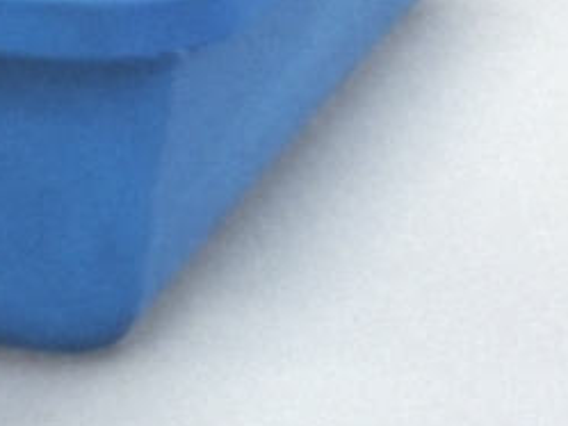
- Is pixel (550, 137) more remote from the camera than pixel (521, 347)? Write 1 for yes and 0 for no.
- 1
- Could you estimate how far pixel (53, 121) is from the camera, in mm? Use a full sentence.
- Relative to the camera, pixel (53, 121) sits at a depth of 496 millimetres.
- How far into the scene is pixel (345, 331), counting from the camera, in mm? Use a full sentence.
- Looking through the camera, pixel (345, 331) is about 540 millimetres away.
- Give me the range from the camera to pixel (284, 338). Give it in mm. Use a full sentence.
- The photo places pixel (284, 338) at a depth of 536 millimetres.
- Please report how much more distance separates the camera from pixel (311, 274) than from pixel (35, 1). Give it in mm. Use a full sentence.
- Pixel (311, 274) sits deeper in the scene than pixel (35, 1), by 93 millimetres.
